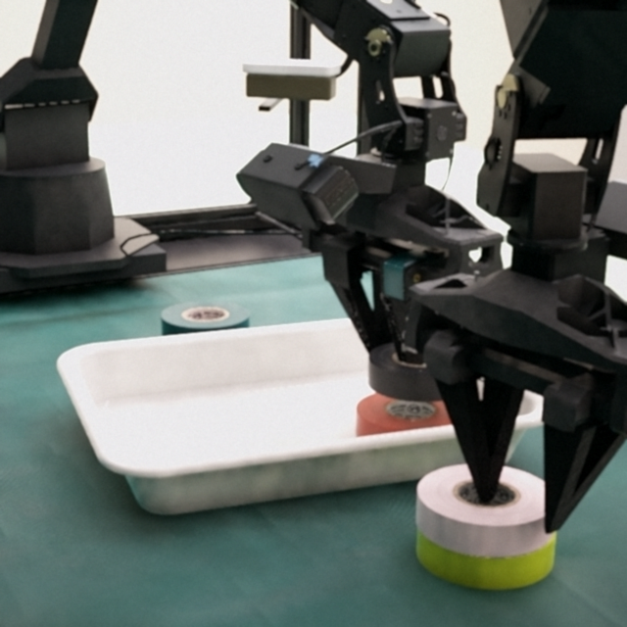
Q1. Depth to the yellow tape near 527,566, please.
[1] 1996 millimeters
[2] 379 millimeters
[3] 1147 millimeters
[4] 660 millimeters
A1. 4

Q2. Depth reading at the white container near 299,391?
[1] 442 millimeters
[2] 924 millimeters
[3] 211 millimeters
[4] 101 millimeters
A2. 2

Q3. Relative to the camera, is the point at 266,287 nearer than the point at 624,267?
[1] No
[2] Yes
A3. 2

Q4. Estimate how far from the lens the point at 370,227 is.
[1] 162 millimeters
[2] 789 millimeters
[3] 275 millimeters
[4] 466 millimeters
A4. 2

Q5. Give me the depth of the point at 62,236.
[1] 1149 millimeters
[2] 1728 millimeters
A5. 1

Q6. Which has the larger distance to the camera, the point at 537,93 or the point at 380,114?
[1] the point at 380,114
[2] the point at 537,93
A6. 1

